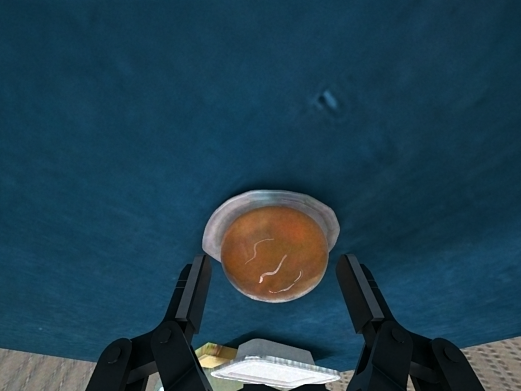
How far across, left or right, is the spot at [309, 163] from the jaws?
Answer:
19 millimetres to the right.
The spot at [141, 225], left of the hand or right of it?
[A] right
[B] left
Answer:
[B]
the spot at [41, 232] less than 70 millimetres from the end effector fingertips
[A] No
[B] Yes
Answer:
[A]
